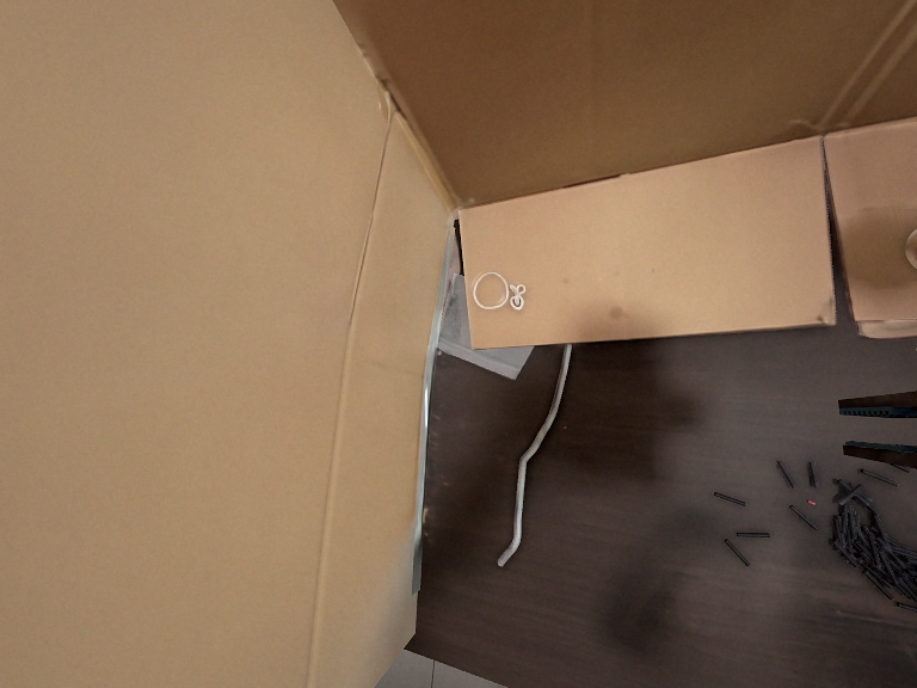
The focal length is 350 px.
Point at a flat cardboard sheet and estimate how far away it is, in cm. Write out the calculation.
Pixel: (644, 260)
Opposite edges: (640, 172), (653, 337)
Span in the image = √((653 − 640)² + (337 − 172)²) = 166 px
Actual span ≈ 18.8 cm
Distance from the camera = focal length × actual span / span in the image = 350 × 18.8 / 166 = 39.6 cm
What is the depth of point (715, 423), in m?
0.342
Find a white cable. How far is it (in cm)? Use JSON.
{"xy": [521, 470], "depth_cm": 38.1}
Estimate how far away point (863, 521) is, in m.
0.294
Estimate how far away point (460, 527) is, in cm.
40.3
